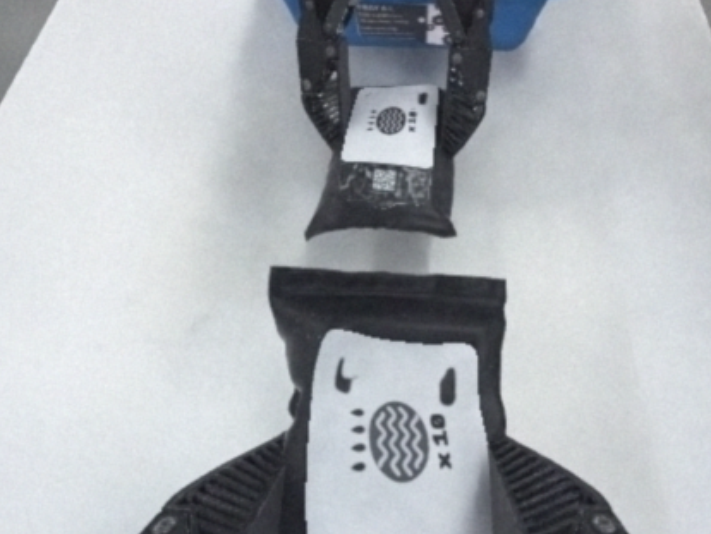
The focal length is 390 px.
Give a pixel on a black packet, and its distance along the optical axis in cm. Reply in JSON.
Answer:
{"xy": [407, 181], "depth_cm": 22.8}

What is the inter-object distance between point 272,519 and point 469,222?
0.702ft

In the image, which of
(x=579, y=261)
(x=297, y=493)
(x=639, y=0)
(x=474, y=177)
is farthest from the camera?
(x=639, y=0)

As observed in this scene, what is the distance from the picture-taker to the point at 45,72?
1.240ft

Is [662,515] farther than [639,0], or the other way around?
[639,0]

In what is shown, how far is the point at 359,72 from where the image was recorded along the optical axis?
33.1 cm

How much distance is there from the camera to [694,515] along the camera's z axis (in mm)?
191

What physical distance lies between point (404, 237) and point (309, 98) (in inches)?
4.25

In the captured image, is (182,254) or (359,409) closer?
(359,409)

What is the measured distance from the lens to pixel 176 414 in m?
0.257

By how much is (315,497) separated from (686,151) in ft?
1.105

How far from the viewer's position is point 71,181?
13.05 inches

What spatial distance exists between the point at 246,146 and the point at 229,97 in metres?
0.055

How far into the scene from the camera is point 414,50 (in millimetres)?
332

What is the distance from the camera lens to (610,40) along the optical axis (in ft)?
1.005

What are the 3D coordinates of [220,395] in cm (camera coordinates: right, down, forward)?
(-7.6, 7.7, 25.7)

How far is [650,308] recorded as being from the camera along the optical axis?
22.9cm

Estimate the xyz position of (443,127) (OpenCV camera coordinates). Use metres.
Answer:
(0.056, -0.085, 0.230)
